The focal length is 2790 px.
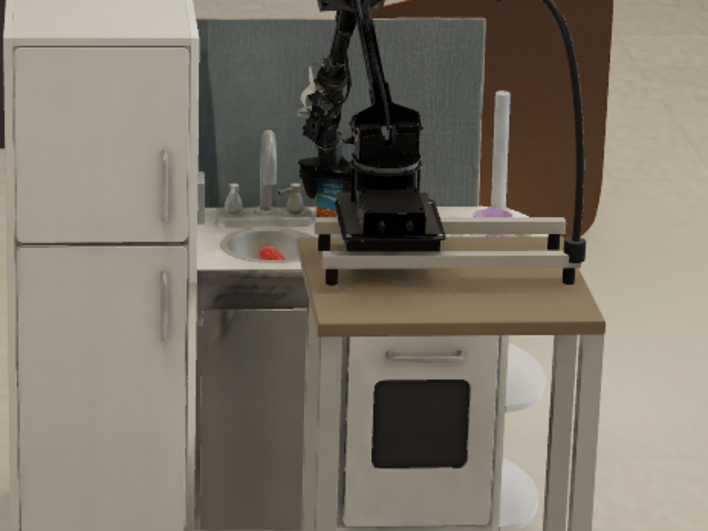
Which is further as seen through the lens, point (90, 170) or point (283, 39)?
point (283, 39)

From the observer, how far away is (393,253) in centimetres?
396.6

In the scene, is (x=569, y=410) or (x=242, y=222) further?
(x=242, y=222)

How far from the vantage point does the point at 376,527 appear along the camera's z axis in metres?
4.482

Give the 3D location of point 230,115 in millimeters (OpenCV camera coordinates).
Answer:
(-203, -245, 4573)

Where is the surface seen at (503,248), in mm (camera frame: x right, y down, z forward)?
(221, -25, 4135)

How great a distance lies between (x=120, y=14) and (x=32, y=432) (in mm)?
663

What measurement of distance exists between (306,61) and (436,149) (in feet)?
0.879

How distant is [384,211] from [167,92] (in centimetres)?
43.7

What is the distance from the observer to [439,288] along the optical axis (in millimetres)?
3969

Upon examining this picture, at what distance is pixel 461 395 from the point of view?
14.465 ft

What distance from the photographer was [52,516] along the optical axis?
14.433 ft

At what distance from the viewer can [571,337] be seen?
408.1cm

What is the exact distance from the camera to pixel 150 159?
4.213 m

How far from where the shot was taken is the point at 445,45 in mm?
4561

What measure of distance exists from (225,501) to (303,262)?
54.5 cm
